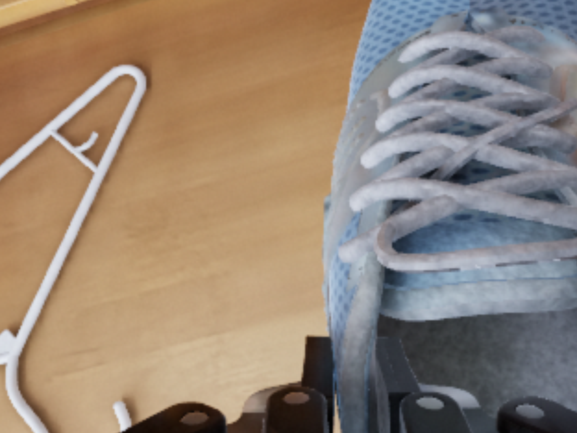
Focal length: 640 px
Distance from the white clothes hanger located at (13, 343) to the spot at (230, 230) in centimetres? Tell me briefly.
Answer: Straight line: 17.3 centimetres.
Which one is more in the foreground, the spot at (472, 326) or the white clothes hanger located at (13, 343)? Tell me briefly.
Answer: It looks like the spot at (472, 326) is nearer.
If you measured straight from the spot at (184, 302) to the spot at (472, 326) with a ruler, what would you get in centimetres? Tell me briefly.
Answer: Roughly 29.5 centimetres.
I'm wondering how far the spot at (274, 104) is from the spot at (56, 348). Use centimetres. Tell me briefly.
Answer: That's roughly 23.9 centimetres.
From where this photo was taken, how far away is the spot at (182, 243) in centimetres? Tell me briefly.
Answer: About 46.8 centimetres from the camera.
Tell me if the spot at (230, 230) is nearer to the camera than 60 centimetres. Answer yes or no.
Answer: Yes.
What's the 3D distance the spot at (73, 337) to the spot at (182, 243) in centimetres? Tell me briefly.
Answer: I'd say 10.2 centimetres.
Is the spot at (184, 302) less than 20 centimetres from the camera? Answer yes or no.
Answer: No.
